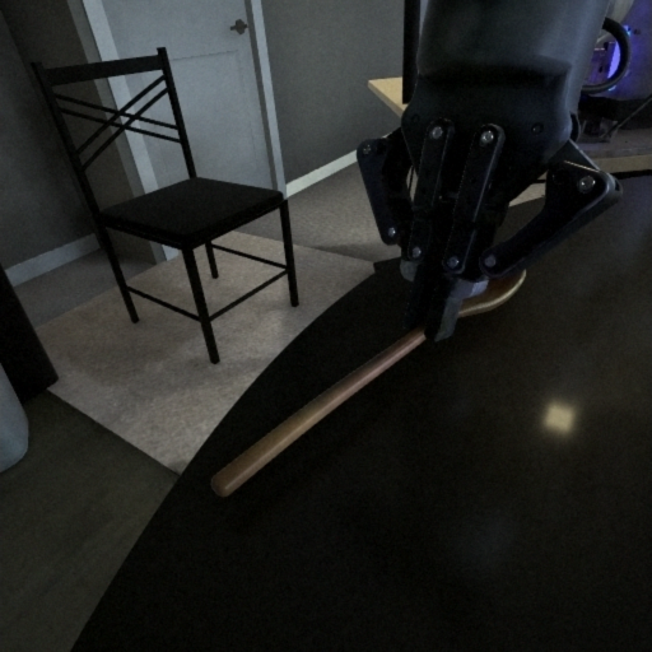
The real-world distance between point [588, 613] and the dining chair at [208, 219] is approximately 129 centimetres.
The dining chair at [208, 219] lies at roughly 128 centimetres from the camera.
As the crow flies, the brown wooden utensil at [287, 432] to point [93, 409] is 134 centimetres.
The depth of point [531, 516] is 16 centimetres.
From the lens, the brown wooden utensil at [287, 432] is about 18 centimetres away.
